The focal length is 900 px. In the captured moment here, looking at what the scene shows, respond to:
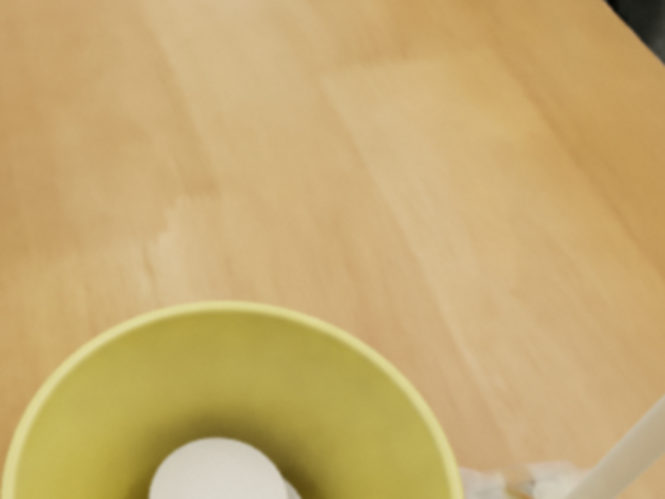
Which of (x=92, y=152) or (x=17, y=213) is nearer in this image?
(x=17, y=213)

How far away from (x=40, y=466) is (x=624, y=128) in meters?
0.281

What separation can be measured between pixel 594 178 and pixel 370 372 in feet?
0.657

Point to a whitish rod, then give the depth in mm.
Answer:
[658, 434], 187 mm

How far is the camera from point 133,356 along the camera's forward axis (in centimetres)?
17.2

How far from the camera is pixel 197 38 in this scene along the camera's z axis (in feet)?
1.237

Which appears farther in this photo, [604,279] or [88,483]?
[604,279]

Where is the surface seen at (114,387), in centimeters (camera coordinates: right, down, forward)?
(-4.3, 2.7, 17.3)

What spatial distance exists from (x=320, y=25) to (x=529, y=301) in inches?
6.37

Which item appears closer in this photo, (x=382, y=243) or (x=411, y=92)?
(x=382, y=243)

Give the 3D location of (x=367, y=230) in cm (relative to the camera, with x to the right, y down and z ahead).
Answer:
(1.1, -0.6, 31.2)

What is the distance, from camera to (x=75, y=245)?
29.0 cm

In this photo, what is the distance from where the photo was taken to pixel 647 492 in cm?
25.8

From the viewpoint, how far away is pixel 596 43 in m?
0.406

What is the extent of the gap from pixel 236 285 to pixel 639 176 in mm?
158

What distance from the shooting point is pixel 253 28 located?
38.6 centimetres

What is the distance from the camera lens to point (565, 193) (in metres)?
0.338

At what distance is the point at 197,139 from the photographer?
1.094ft
